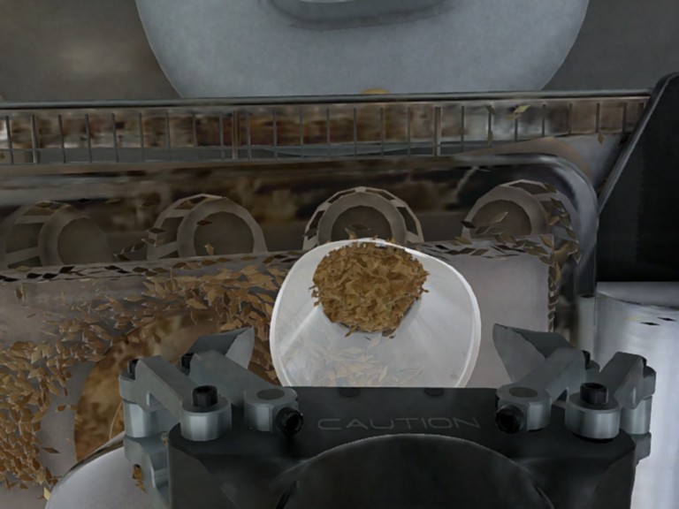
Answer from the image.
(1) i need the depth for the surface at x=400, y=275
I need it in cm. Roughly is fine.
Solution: 26 centimetres
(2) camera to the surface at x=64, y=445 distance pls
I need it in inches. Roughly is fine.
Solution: 12 inches
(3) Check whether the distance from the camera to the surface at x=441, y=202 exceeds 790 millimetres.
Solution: nope
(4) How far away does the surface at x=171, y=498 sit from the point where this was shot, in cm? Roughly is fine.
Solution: 12 centimetres
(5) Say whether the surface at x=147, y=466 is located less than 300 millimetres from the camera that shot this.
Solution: yep
